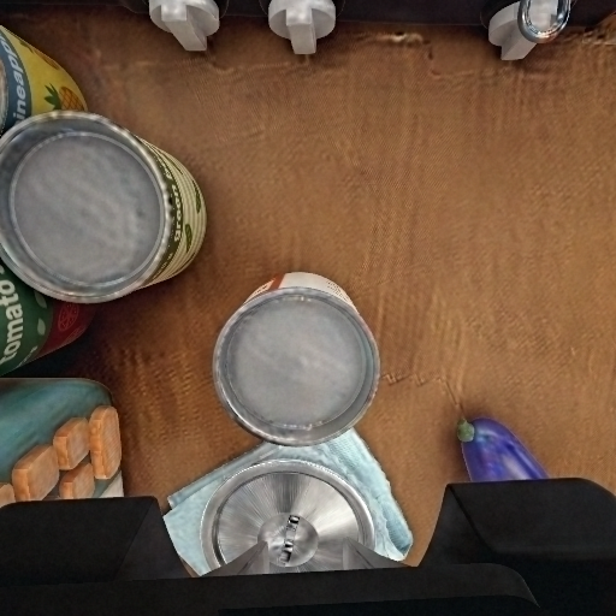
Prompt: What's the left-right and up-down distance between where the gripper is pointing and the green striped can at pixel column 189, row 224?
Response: Left: 4.8 cm / up: 10.9 cm.

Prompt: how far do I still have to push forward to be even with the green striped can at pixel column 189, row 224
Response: Approx. 6.6 cm.

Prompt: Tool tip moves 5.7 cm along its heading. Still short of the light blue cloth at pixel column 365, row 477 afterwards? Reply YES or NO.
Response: YES.

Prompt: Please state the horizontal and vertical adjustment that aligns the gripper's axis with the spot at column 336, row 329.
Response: Right: 1.4 cm / up: 7.0 cm.

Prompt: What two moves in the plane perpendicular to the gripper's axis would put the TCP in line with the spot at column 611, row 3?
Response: Right: 12.9 cm / up: 19.6 cm.

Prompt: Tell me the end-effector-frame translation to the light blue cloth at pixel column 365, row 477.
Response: Right: 3.6 cm / down: 3.4 cm / forward: 7.2 cm.

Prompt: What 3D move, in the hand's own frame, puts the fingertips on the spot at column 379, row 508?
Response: Right: 4.4 cm / down: 5.1 cm / forward: 6.6 cm.

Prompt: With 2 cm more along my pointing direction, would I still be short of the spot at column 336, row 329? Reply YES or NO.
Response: YES.

